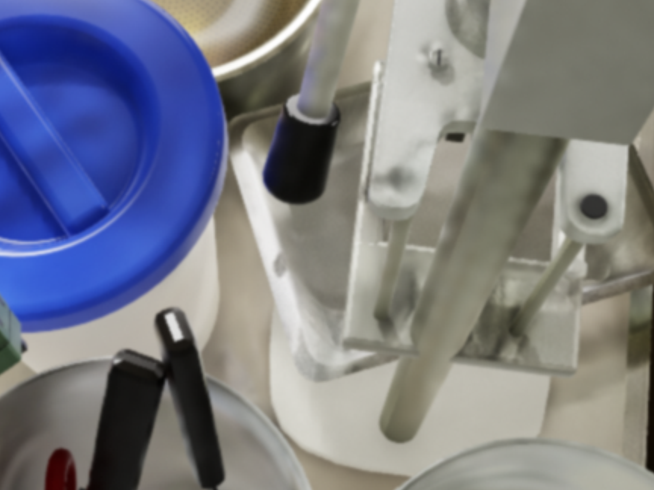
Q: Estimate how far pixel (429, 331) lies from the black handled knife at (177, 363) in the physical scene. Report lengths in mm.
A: 113 millimeters
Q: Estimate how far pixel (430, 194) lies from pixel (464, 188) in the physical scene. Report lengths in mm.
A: 401 millimeters
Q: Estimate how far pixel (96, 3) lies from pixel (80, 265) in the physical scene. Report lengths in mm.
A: 134 millimeters
